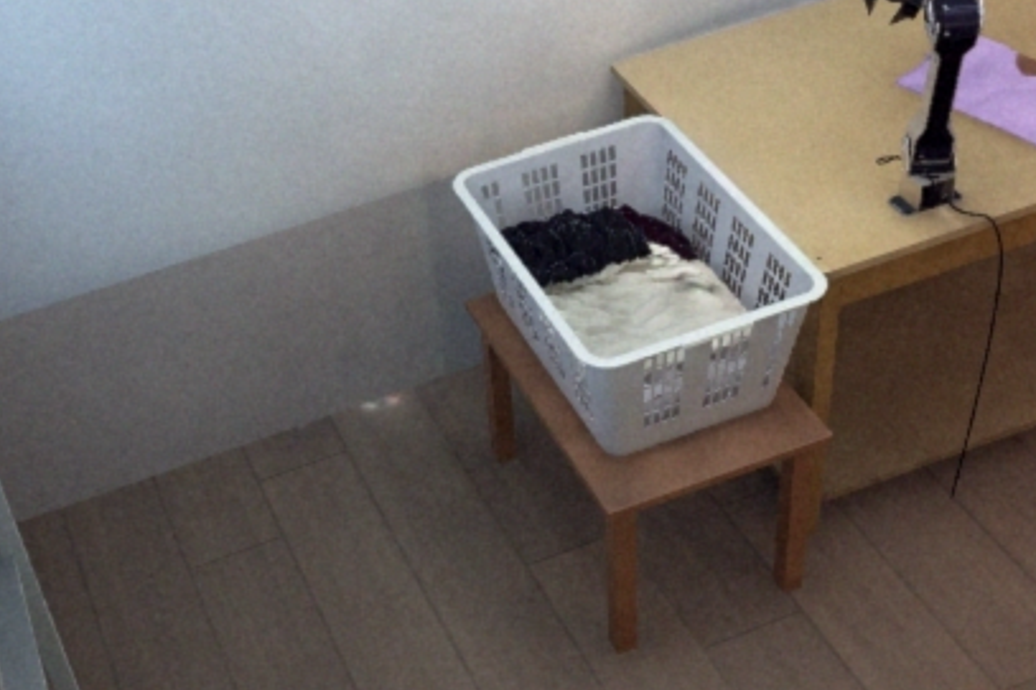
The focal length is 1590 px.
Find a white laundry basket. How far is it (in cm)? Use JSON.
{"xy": [637, 187], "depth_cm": 307.2}
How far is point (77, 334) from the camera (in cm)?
314.2
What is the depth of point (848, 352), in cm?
331.2
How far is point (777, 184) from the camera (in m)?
2.812
